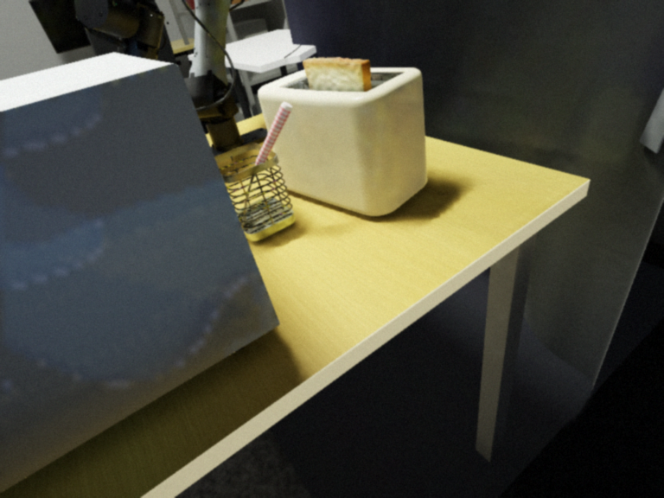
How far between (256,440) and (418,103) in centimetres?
100.8

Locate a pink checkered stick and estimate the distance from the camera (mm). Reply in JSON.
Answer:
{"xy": [282, 111], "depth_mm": 449}

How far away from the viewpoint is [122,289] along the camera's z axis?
0.275 meters

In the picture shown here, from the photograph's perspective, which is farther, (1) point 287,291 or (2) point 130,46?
(2) point 130,46

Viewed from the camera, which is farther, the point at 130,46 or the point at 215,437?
the point at 130,46

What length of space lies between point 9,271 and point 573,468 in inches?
44.68

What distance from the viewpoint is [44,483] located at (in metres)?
0.310

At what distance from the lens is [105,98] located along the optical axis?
0.742 feet

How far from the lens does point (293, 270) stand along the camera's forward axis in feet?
1.555

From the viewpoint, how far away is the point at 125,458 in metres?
0.315

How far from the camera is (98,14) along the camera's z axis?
52.7 centimetres

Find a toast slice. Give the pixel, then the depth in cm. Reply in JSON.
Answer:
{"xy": [347, 76], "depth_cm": 46.0}

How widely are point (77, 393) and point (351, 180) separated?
36.6 cm

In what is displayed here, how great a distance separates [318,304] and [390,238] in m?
0.137

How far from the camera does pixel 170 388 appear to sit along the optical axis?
0.332m

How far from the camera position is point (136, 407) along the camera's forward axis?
0.320 m

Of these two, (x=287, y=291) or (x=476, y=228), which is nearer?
(x=287, y=291)

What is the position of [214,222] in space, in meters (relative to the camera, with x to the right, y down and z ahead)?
(-0.089, -0.020, 0.294)

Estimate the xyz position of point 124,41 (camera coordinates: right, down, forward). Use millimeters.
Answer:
(-324, -323, 604)
